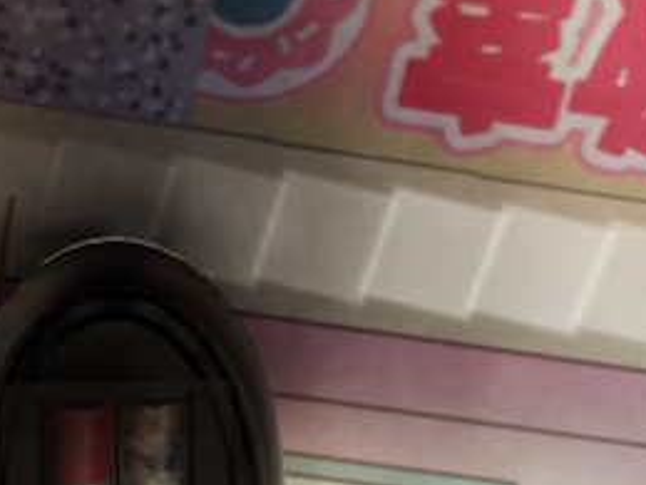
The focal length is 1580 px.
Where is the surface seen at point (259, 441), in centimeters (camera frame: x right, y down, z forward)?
(-0.9, 2.8, 22.6)

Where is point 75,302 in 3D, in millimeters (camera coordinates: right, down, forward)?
(-34, 8, 213)

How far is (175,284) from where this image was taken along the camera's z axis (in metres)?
0.216

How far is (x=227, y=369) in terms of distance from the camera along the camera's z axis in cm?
22.1

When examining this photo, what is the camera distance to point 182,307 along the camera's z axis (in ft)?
0.708

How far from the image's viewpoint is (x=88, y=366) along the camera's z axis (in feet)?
0.714

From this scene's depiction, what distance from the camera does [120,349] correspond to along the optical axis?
0.712 feet

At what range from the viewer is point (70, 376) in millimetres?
218

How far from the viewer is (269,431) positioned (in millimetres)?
228

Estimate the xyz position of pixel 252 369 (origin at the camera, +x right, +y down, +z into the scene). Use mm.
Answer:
(-10, 18, 224)

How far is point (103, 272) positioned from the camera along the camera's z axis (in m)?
0.214

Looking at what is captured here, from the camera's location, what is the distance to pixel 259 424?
226mm
